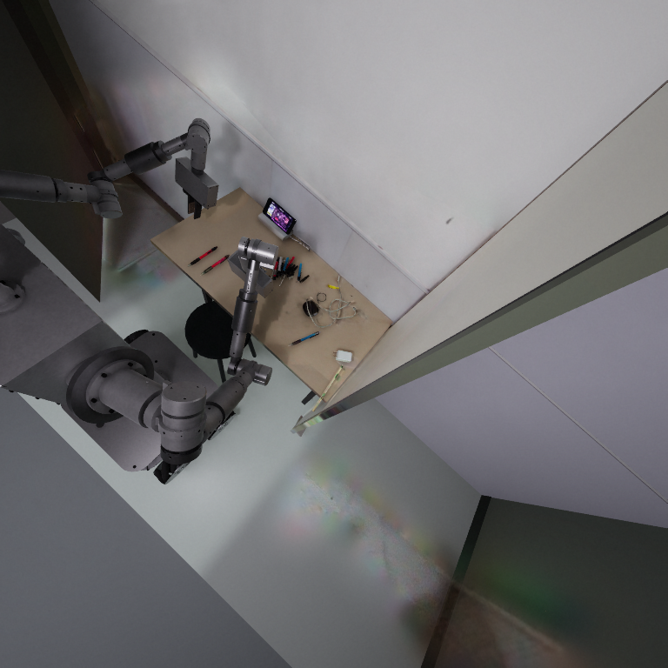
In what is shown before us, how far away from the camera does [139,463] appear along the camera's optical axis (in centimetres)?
126.4

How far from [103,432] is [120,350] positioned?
935mm

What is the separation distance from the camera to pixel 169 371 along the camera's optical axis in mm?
1423

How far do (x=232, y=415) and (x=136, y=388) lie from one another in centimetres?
103.5

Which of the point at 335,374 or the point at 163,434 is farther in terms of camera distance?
the point at 335,374

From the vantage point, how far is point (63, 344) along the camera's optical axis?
551mm

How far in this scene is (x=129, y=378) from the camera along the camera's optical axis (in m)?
0.596

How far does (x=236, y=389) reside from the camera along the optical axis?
0.768 m

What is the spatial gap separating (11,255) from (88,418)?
1.156ft

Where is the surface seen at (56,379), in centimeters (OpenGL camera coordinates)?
(-55.7, -9.2, -59.9)

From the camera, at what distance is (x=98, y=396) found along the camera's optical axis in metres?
0.592

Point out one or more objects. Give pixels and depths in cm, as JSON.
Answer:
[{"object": "phone", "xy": [271, 205], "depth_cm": 124.3}]

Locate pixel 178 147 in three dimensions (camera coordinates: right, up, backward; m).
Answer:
(-0.451, 0.541, -0.867)

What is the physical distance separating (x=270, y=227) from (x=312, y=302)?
1.254 feet

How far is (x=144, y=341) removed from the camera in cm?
144.5

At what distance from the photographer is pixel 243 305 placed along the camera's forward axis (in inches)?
32.69

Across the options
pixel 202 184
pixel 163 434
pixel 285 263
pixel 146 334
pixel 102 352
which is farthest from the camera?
pixel 146 334

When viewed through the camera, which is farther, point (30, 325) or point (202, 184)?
point (202, 184)
